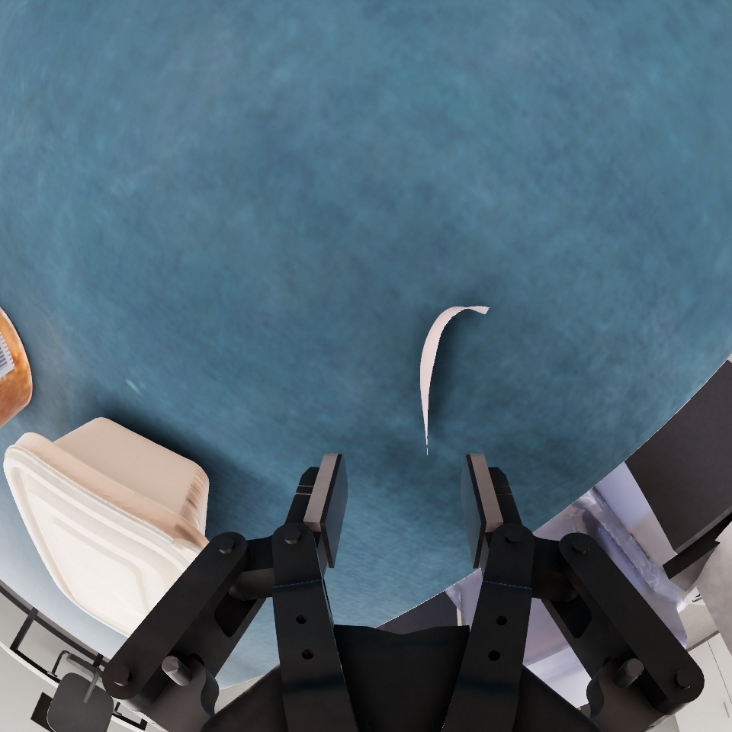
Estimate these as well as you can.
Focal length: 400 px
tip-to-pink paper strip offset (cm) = right 2, up 5 and forward 3
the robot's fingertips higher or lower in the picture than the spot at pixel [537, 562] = higher
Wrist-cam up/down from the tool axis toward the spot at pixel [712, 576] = down
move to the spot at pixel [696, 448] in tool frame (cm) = right 24, down 8 and forward 11
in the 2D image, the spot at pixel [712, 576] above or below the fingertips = below
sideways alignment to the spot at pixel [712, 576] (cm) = right 23
